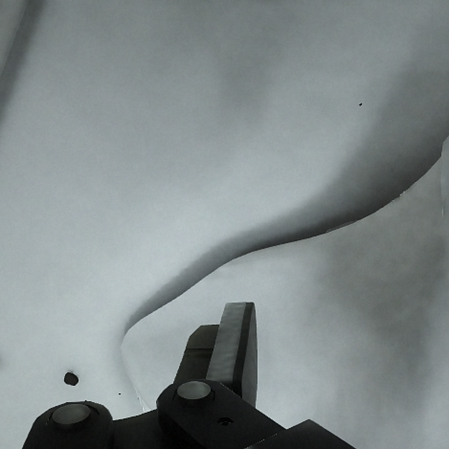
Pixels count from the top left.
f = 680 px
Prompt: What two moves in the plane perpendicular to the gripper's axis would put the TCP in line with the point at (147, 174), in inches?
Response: 3.2 to the left; 0.8 up

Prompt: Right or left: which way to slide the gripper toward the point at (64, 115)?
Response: left

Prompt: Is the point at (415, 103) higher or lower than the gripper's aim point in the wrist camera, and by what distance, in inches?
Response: 1.7 up

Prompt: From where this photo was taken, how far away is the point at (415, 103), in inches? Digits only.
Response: 8.3

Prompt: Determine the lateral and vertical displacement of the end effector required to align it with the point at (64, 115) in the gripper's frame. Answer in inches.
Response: 4.2 to the left; 1.5 up

